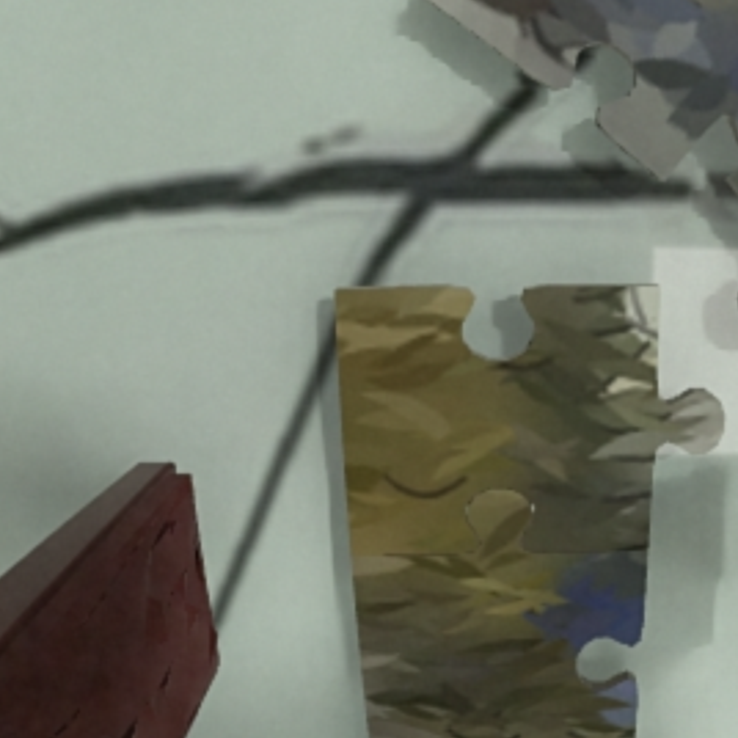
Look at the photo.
Input: In this picture, how far from the camera is the spot at pixel <422, 403> (centimeters)? Reply in plain English.
Output: Judging by eye, the spot at pixel <422, 403> is 8.5 cm from the camera.
Input: Let me know the depth of the olive puzzle strip seen at <541, 475>. (Unit: centimeters) Reply in plain English.
Output: Relative to the camera, the olive puzzle strip seen at <541, 475> sits at a depth of 8.5 cm.
Input: What's the distance to the spot at pixel <670, 103> from the camera position (centimeters)? Reply in plain English.
Output: The distance from the camera to the spot at pixel <670, 103> is 7.6 cm.
Input: How far does the camera sit from the spot at pixel <609, 488> (centimeters)? Reply in plain English.
Output: The distance between the camera and the spot at pixel <609, 488> comes out to 8.5 cm.
Input: How far into the scene is the spot at pixel <362, 323>, counting from the camera (centimeters)? Reply in plain English.
Output: The depth at the spot at pixel <362, 323> is 8.4 cm.
